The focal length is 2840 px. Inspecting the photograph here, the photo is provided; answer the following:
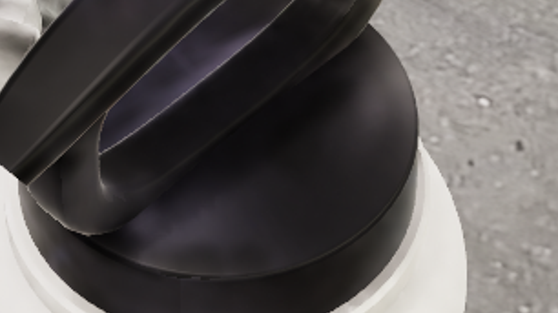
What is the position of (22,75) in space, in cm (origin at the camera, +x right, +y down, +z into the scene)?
(-3.9, -1.2, 43.4)

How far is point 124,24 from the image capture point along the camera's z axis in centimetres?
43.4

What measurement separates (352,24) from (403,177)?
0.099 ft

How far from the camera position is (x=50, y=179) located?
445 millimetres

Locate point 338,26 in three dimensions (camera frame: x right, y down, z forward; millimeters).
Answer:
(10, -22, 486)

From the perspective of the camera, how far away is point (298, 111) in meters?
0.48

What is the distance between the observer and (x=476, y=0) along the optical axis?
81.7 cm

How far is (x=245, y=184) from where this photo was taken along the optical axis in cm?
47.0

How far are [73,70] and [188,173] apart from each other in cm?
4.5

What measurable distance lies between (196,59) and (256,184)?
29 mm

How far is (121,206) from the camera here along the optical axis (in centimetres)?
46.1

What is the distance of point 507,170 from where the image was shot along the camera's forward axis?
0.78m

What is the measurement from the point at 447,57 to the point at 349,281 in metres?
0.33

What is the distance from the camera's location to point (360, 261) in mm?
473

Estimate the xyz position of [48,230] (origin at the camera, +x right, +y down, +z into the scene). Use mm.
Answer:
(-38, 12, 474)

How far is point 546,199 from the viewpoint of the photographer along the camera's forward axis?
0.77m
